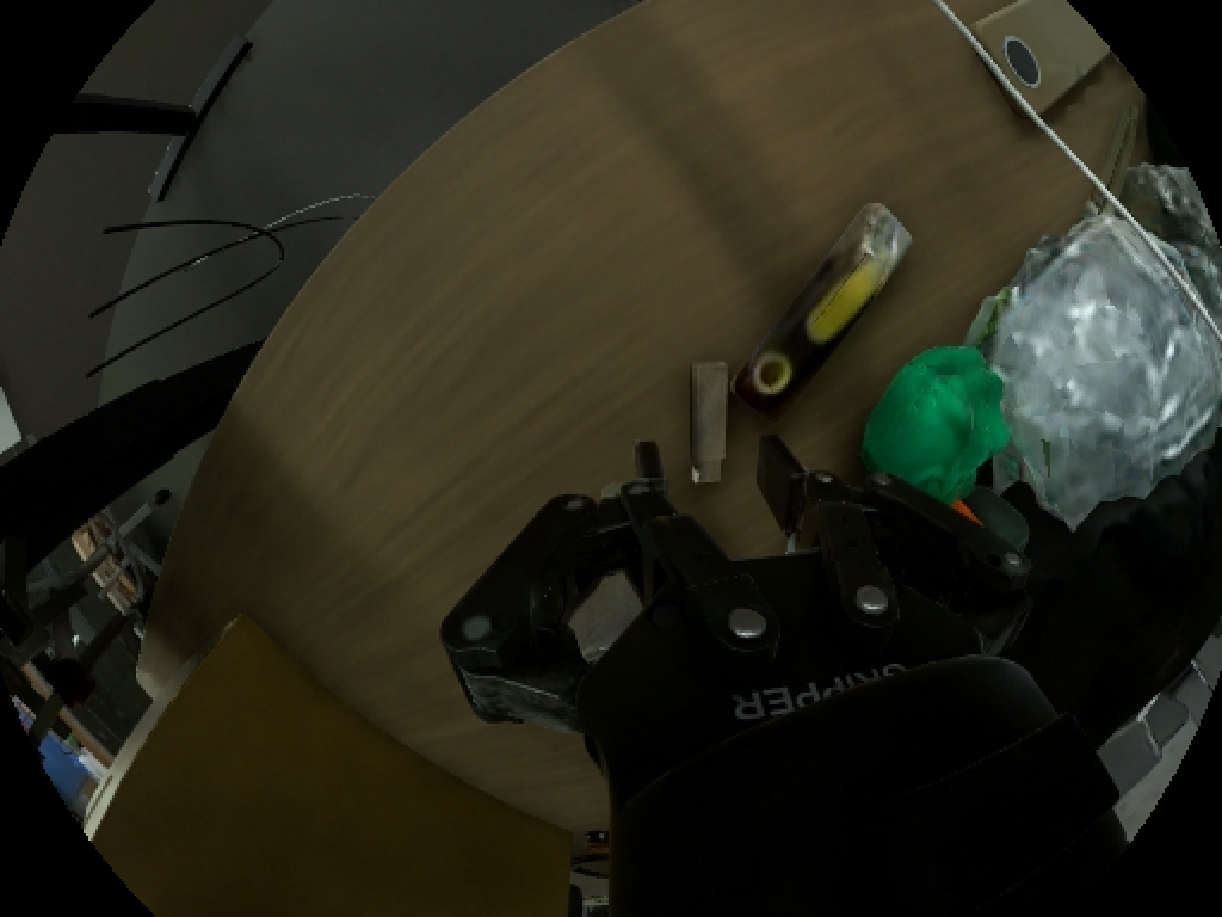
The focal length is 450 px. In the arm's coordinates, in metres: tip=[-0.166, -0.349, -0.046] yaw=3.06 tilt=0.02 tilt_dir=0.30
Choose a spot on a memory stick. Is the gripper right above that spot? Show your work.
Memory stick: at (712, 402)
Going straight down, the gripper lands at: (698, 442)
Gap right in the image: about 0.007 m
Gap up in the image: about 0.018 m
Image right, in the arm's axes = (cos(yaw), sin(yaw)) = (cos(3.06), sin(3.06)) = (-0.997, 0.082)
Image up, in the arm's axes = (-sin(yaw), cos(yaw)) = (-0.082, -0.997)
Move = gap right * image right + gap up * image up = 0.007 * (-0.997, 0.082) + 0.018 * (-0.082, -0.997) = (-0.008, -0.017) m
Target = tip + move = (-0.166, -0.349) + (-0.008, -0.017) = (-0.174, -0.366) m
Length of the move = sqrt((-0.008)^2 + (-0.017)^2) = 0.019 m
Lined up (within 0.02 m)? 0.019 < 0.02, so yes
